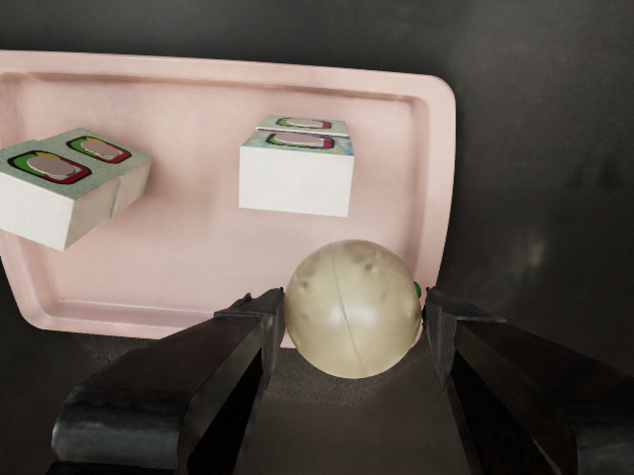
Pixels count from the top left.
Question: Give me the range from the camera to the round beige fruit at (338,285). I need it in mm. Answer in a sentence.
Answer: Looking through the camera, the round beige fruit at (338,285) is about 124 mm away.

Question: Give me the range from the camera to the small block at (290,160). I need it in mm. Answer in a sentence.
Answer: Looking through the camera, the small block at (290,160) is about 147 mm away.

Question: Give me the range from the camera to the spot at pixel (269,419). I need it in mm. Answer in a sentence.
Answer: Looking through the camera, the spot at pixel (269,419) is about 293 mm away.

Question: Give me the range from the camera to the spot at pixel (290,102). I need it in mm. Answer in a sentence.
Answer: Looking through the camera, the spot at pixel (290,102) is about 212 mm away.

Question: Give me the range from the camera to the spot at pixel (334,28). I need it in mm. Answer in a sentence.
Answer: Looking through the camera, the spot at pixel (334,28) is about 201 mm away.

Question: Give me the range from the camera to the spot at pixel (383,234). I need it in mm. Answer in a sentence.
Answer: Looking through the camera, the spot at pixel (383,234) is about 235 mm away.

